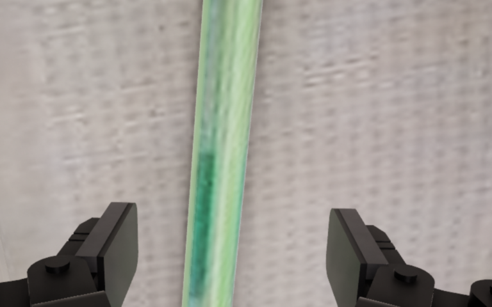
Right or left: which way to slide the gripper toward the spot at <213, 164>? left
Right or left: which way to slide the gripper toward the spot at <206, 77>? left
How far must you still advance to be level with the spot at <213, 164>? I need it in m. Number only. 0.09
sideways and vertical correction to aim the gripper at the spot at <227, 238>? I need it in m. Number only. Positive means right and up. [0.00, -0.04]
How should the TCP move vertically in its camera image, up or down, to point straight at the spot at <206, 77>? up
What's the remaining forward stroke to the spot at <206, 77>? I need it in m. Number only. 0.09
